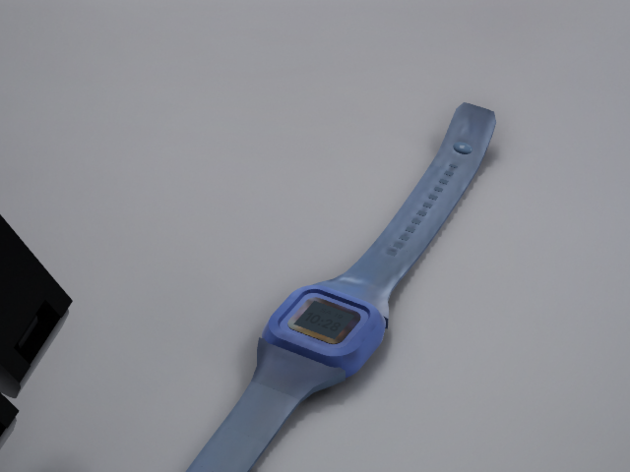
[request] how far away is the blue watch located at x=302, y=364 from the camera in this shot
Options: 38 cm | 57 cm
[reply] 57 cm
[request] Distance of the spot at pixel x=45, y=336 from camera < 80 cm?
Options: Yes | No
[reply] Yes
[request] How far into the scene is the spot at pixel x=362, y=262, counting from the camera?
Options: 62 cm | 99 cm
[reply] 62 cm
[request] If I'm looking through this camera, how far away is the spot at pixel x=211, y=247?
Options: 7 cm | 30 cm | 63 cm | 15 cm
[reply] 63 cm
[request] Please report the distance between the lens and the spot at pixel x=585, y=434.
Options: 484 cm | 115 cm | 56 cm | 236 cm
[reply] 56 cm
